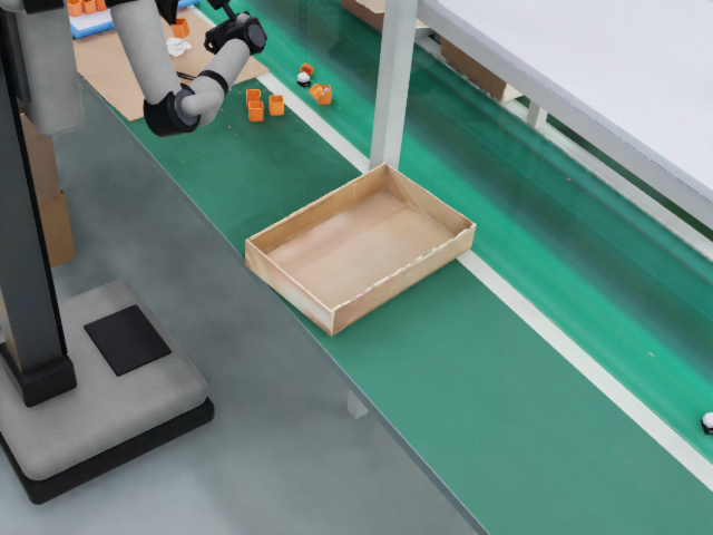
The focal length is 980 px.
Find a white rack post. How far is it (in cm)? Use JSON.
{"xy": [390, 105], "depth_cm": 192.6}
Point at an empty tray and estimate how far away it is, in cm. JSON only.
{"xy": [374, 243], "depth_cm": 193.3}
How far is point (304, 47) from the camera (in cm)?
248.6
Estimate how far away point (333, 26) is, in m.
2.575
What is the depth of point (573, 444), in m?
1.607
